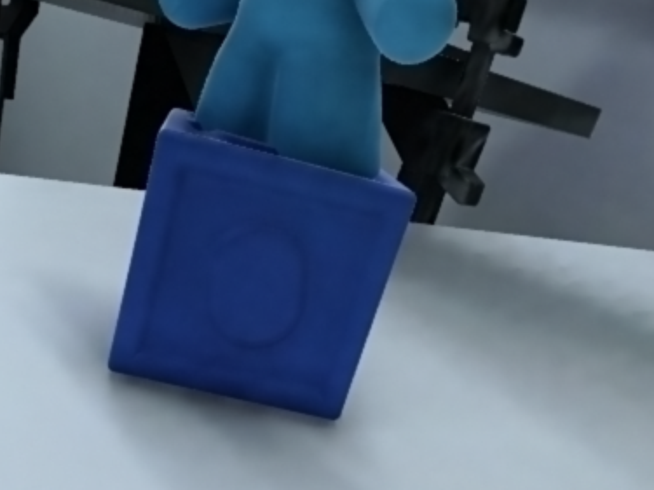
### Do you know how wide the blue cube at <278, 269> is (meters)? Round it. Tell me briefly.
Maybe 0.05 m.

